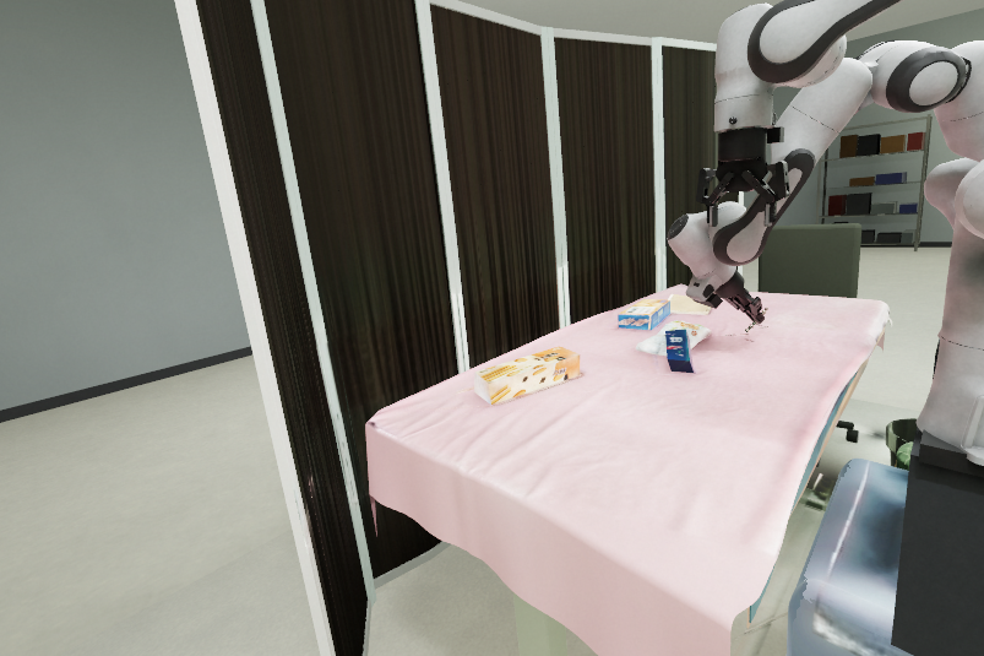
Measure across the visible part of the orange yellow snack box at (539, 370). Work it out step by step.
Physical size ≈ 24.4 cm
Endpoints: (474, 391), (579, 358)
Size in the image = √((579 − 474)² + (391 − 358)²) = 110 px
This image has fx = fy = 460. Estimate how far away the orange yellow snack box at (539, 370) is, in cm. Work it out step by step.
Distance = focal length × physical size / size in the image = 460 × 24.4 / 110 = 102.0 cm
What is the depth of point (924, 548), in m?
0.666
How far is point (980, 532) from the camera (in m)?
0.618
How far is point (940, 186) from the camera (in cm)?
98.1
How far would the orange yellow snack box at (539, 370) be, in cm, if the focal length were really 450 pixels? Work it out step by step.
Distance = focal length × physical size / size in the image = 450 × 24.4 / 110 = 99.8 cm
